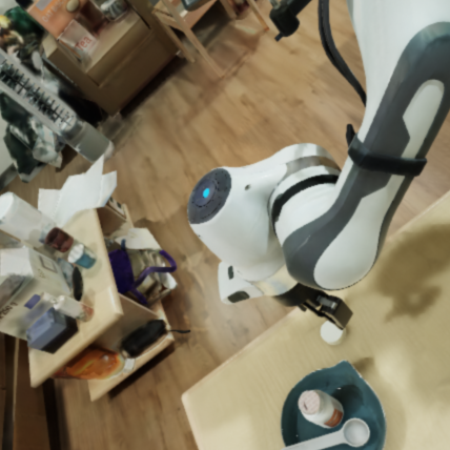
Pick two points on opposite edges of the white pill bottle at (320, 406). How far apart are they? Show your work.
Real size ≈ 4.9 cm
Edge pixels: (313, 422), (327, 394)
Size in the image = √((327 - 313)² + (422 - 394)²) = 31 px
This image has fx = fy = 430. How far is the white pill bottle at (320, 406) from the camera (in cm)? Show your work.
Distance = focal length × real size / size in the image = 430 × 4.9 / 31 = 68.0 cm
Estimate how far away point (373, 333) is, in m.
0.76
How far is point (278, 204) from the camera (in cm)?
45.8
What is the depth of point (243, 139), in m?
2.45
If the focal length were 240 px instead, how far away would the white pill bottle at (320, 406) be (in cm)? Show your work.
Distance = focal length × real size / size in the image = 240 × 4.9 / 31 = 37.9 cm
